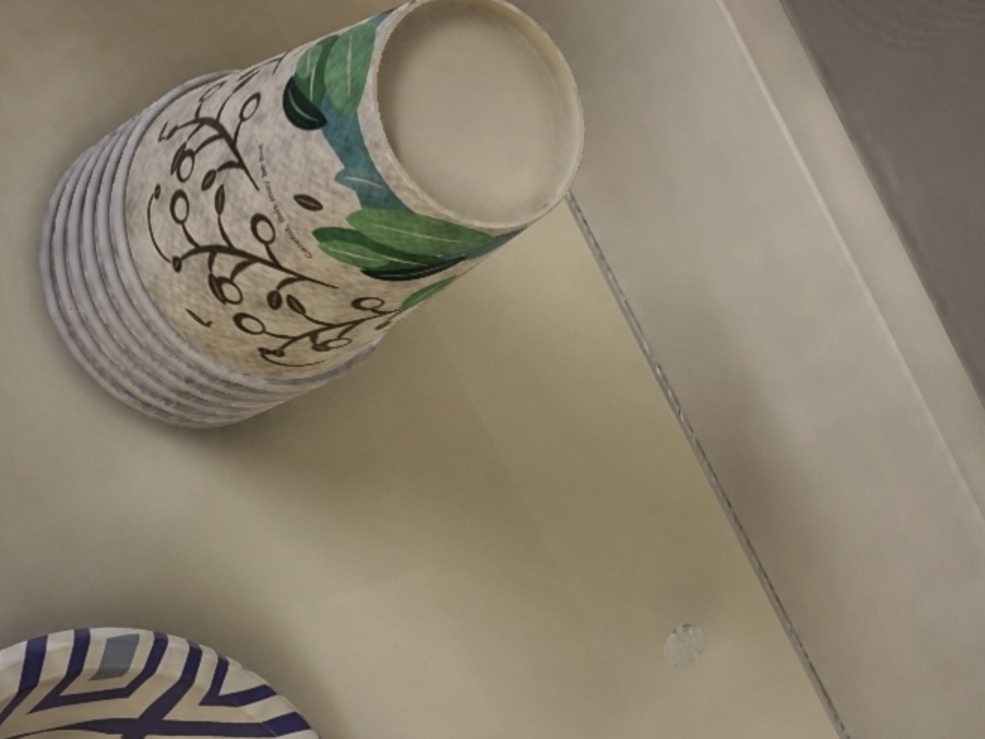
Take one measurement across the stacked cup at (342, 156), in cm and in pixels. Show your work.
Physical span: about 7.5 cm
Opposite edges: (302, 45), (402, 321)
Span in pixels = sqrt((402 - 302)^2 + (321 - 45)^2) = 294 px
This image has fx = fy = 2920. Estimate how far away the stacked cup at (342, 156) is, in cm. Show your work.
Depth = focal length * physical span / span in pixels = 2920 * 7.5 / 294 = 74.5 cm
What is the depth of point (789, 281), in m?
0.846
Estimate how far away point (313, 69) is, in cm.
70.3
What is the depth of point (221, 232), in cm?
72.9
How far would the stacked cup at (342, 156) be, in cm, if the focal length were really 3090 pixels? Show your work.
Depth = focal length * physical span / span in pixels = 3090 * 7.5 / 294 = 78.8 cm
